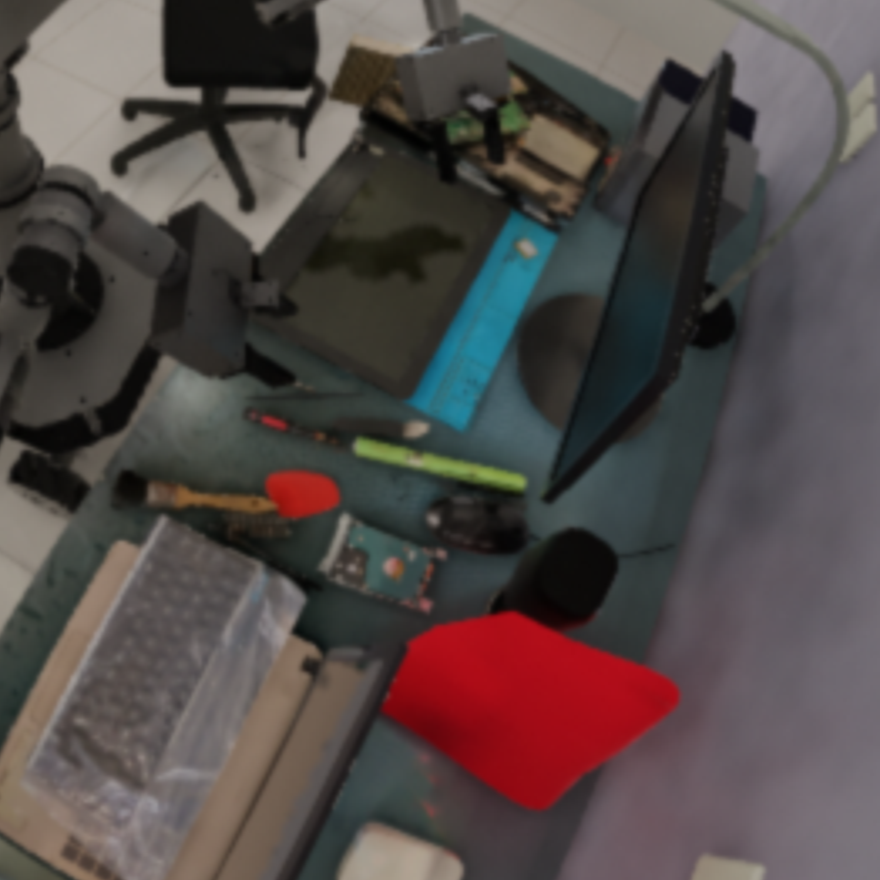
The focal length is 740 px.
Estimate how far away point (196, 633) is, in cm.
69.6
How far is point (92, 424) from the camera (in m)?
1.38
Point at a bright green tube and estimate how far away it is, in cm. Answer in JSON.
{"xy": [502, 485], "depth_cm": 87.3}
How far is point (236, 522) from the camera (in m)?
0.78
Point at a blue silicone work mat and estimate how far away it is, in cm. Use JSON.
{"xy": [498, 314], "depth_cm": 99.1}
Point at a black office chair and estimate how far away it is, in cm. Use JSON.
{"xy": [206, 58], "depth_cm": 163.0}
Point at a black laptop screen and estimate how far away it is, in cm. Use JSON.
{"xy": [354, 300], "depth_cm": 93.5}
